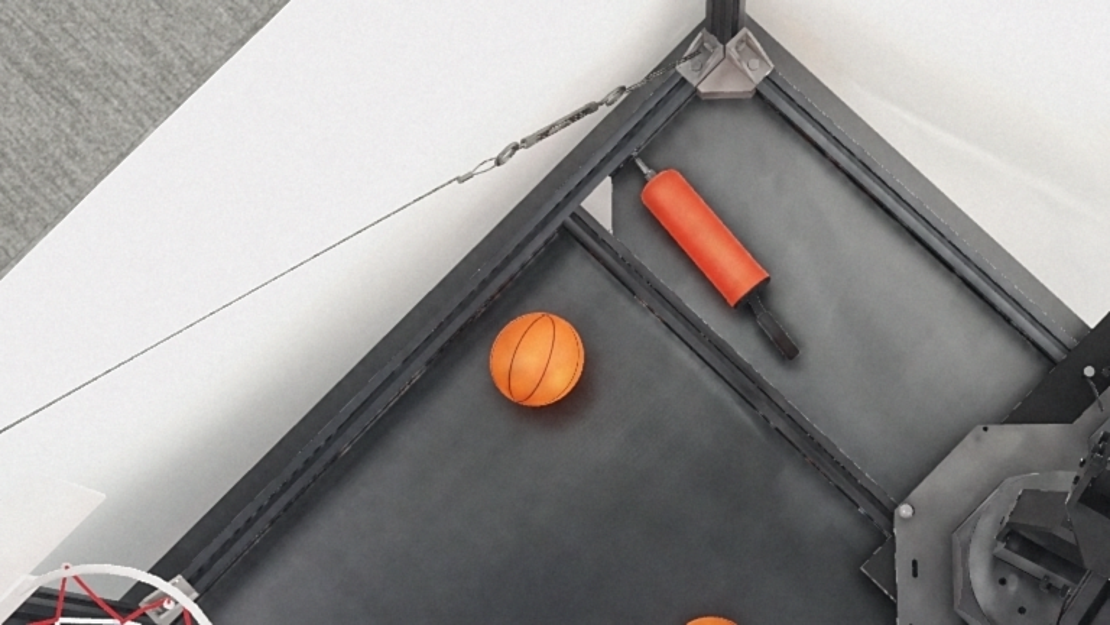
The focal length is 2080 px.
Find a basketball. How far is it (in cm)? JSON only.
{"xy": [541, 376], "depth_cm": 145.4}
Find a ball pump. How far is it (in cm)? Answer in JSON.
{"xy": [668, 197], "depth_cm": 150.6}
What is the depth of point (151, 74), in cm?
236.4
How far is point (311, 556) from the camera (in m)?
1.505
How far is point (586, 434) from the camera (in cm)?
150.7
